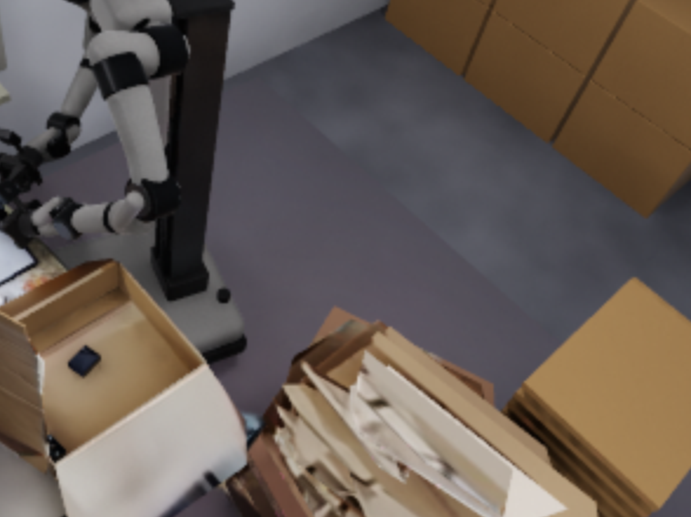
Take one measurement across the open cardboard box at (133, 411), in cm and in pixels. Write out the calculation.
True span: about 54.9 cm
Edge pixels: (81, 263), (171, 516)
Span in pixels = sqrt((171 - 81)^2 + (516 - 263)^2) = 269 px
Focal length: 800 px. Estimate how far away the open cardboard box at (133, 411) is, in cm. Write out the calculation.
Distance = focal length * true span / span in pixels = 800 * 54.9 / 269 = 163.3 cm
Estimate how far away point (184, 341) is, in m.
1.625
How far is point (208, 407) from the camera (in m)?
1.558
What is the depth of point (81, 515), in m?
1.394
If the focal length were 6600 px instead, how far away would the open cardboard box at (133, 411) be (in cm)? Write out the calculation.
Distance = focal length * true span / span in pixels = 6600 * 54.9 / 269 = 1347.0 cm
